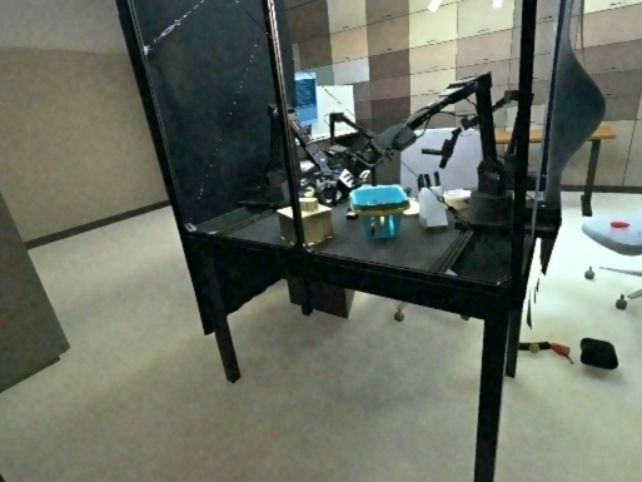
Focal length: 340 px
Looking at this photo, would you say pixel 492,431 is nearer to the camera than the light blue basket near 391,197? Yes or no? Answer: Yes.
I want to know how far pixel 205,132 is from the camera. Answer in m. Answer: 1.43 meters.
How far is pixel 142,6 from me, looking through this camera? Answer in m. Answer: 1.16 meters.
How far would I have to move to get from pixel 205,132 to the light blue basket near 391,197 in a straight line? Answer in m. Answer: 0.82 meters.
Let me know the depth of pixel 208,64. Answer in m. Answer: 1.40 meters.
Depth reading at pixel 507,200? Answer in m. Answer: 1.03 meters.
